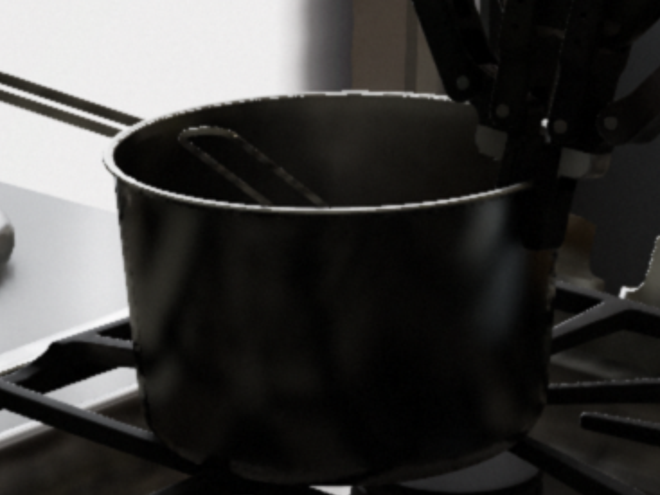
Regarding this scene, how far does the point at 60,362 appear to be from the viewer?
116.6 centimetres

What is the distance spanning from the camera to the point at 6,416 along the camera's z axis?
1.21 metres

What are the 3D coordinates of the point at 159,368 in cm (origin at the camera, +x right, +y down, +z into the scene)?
(-6.1, 4.3, 103.3)

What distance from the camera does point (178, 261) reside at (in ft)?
3.29

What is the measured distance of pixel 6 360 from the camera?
1.27 m

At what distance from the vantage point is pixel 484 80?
3.312 feet

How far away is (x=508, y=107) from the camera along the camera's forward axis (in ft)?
3.28

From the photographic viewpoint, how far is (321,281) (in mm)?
983

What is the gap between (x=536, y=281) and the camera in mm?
1026

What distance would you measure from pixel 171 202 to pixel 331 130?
5.92 inches

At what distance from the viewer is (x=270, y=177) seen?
3.718 ft

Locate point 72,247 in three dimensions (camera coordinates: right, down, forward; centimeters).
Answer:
(-12.8, 0.0, 144.0)

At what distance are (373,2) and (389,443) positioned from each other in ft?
4.83

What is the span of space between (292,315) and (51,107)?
187 millimetres

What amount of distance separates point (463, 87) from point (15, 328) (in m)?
0.38

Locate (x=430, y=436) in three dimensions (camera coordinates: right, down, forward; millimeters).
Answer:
(35, 66, 1010)
